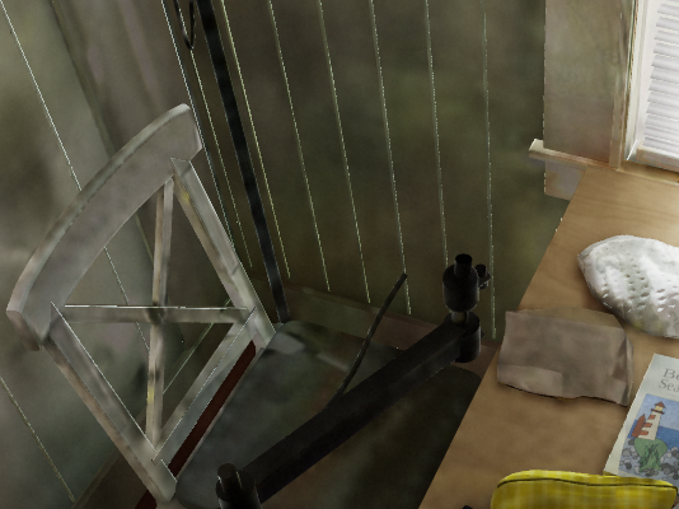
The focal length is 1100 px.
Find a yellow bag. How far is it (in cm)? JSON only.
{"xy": [523, 508], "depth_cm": 129.1}
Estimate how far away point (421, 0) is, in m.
1.68
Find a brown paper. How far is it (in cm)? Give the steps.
Location: (563, 340)
Edges: (502, 342), (633, 364)
Size in the image = √((633 - 502)² + (364 - 342)²) = 133 px
True size ≈ 17.7 cm
Distance = focal length × true size / size in the image = 1100 × 17.7 / 133 = 146.4 cm
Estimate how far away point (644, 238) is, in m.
1.57
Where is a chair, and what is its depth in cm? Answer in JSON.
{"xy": [43, 306], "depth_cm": 141.1}
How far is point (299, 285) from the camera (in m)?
2.37
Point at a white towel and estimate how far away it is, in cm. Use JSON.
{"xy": [650, 293], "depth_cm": 149.2}
